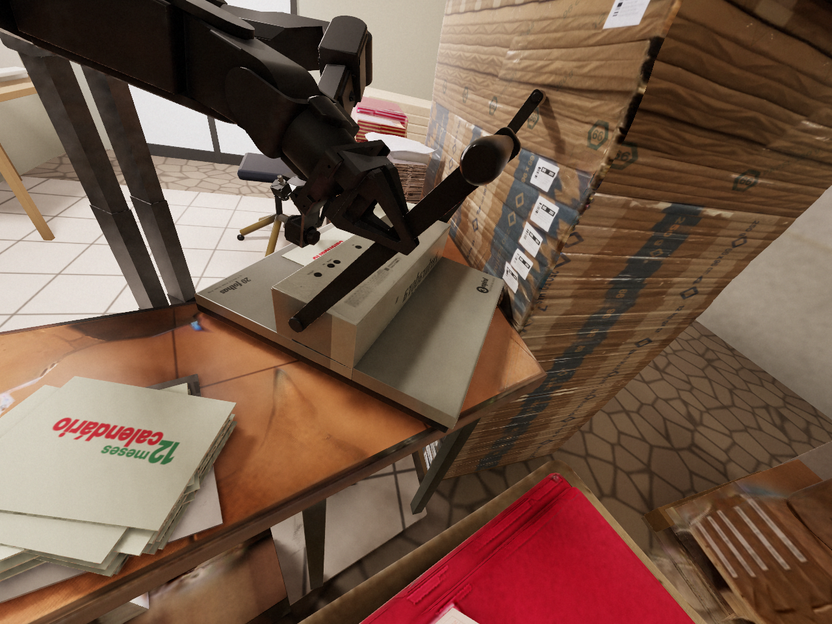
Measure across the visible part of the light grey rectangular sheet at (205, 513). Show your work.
True size: about 4.5 cm
Endpoints: (189, 504), (223, 524)
Size in the image = sqrt((223 - 189)^2 + (524 - 504)^2) = 39 px
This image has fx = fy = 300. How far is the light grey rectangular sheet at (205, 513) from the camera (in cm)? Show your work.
Distance from the camera = focal length * true size / size in the image = 300 * 4.5 / 39 = 34.6 cm
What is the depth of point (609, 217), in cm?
55.2
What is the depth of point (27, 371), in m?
0.412
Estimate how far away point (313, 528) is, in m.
0.587
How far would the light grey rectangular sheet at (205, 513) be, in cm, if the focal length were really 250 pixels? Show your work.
Distance from the camera = focal length * true size / size in the image = 250 * 4.5 / 39 = 28.8 cm
